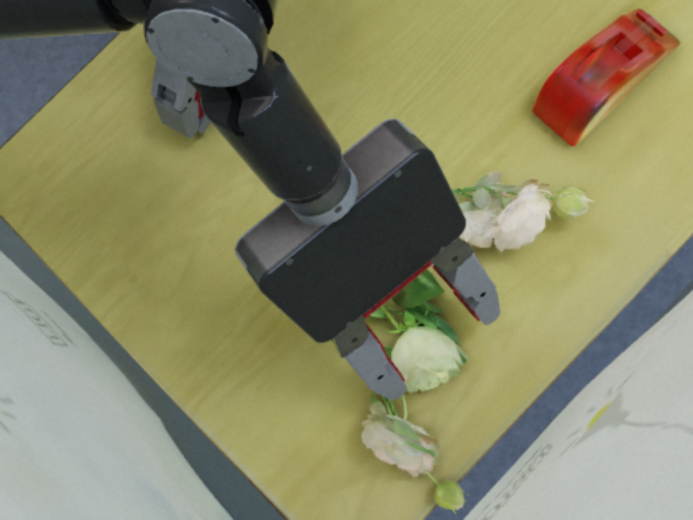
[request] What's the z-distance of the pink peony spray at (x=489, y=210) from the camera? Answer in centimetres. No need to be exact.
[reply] Roughly 76 centimeters
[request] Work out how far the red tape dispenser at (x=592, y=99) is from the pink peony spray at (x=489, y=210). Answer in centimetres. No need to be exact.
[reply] Roughly 14 centimeters
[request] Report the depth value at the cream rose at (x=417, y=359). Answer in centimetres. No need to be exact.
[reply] Roughly 72 centimeters
